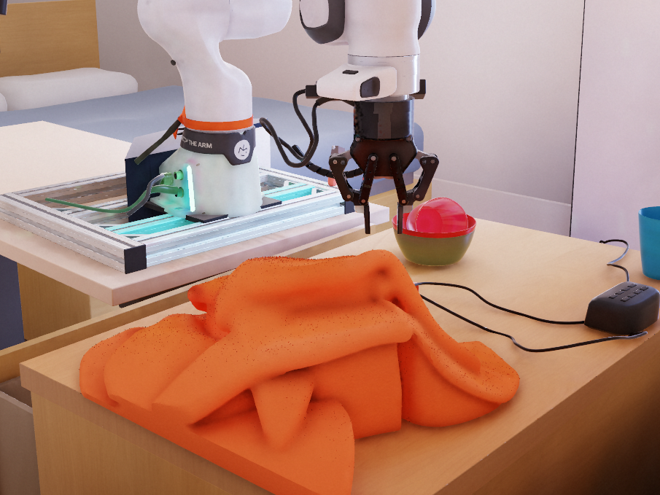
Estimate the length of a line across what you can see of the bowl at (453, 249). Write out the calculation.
True size ≈ 9.7 cm
Edges: (398, 246), (468, 247)
Apparent size = √((468 − 398)² + (247 − 246)²) = 70 px
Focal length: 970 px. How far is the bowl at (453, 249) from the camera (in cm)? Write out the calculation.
Distance from the camera = focal length × true size ÷ apparent size = 970 × 9.7 ÷ 70 = 134.4 cm
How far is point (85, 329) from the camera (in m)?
1.28
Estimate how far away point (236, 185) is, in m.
1.58
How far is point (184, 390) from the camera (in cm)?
85.5
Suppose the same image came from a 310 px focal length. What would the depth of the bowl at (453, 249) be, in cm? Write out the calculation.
Distance from the camera = focal length × true size ÷ apparent size = 310 × 9.7 ÷ 70 = 43.0 cm
